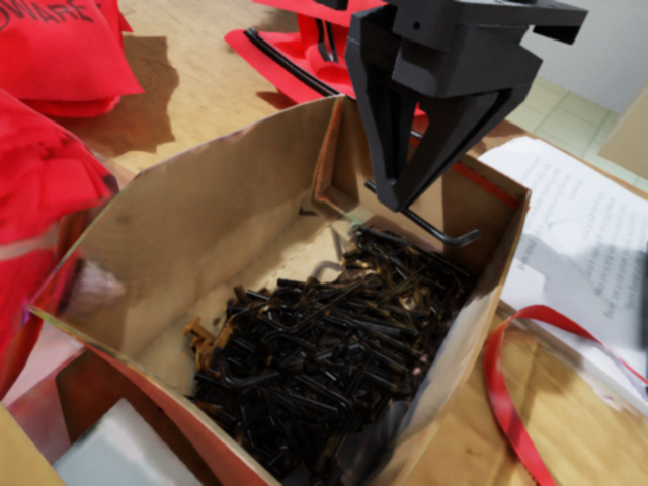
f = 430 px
**In terms of distance from the camera, does the thin metal rod at pixel (401, 241) exceed the red strap ribbons at pixel (524, 455)?**
Yes.

**Report the depth value at the surface at (464, 318). Answer in millimetres.**
About 213 millimeters.

**I'd like to know which is nearer the camera: the surface at (303, 485) or the surface at (497, 245).**
The surface at (303, 485).

